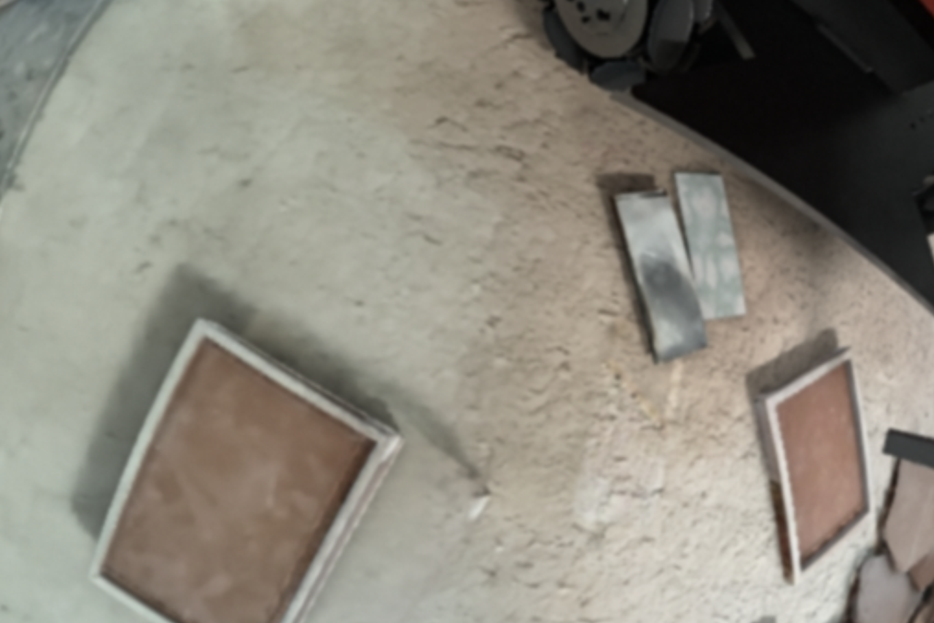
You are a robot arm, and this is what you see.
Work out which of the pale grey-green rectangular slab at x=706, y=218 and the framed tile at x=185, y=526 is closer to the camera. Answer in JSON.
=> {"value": "framed tile"}
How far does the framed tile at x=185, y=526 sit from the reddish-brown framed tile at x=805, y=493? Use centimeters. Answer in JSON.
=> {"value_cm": 47.9}
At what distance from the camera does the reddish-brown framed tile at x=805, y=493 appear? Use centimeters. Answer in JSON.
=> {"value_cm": 38.4}
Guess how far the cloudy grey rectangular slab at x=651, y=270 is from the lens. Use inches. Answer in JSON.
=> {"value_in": 13.3}
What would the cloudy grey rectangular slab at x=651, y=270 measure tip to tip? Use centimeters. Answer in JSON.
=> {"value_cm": 12.4}
